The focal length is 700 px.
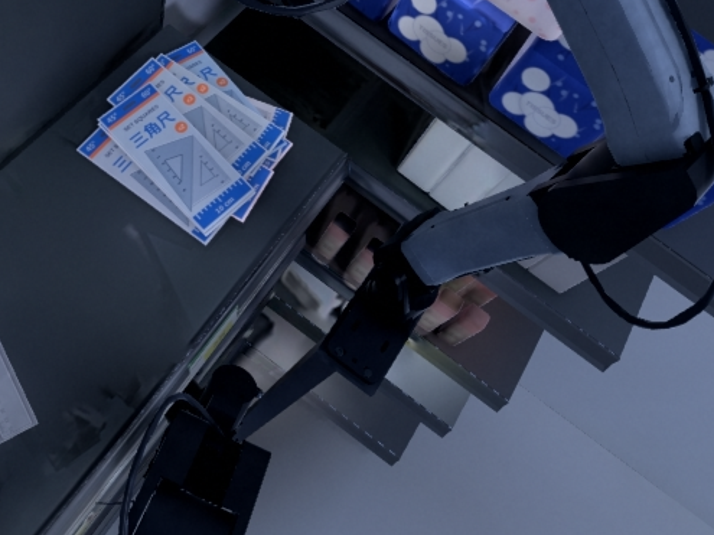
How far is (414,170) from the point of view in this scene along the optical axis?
1.201 metres

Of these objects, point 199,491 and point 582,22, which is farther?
point 199,491

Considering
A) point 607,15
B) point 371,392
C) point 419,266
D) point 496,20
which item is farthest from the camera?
point 496,20

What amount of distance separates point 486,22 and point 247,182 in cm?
35.7

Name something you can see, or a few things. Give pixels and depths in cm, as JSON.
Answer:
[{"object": "set square packet", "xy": [182, 156], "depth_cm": 82.1}]

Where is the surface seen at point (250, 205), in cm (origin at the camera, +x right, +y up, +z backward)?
(-13.1, 7.6, -84.1)

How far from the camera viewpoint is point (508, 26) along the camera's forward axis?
86.1cm

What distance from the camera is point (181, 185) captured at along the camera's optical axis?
0.813 metres

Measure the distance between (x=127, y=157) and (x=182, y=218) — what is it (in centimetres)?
10.0

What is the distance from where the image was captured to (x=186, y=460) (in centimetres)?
58.8

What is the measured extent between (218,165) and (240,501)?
0.402 meters

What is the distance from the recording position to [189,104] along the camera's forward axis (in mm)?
844

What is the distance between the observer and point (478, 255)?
621 mm

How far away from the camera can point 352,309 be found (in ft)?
2.658

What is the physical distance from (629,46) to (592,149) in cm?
12.3

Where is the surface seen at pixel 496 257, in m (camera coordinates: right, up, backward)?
(0.118, 0.010, -0.605)

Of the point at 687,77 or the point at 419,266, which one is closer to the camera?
the point at 687,77

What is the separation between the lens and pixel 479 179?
1126 mm
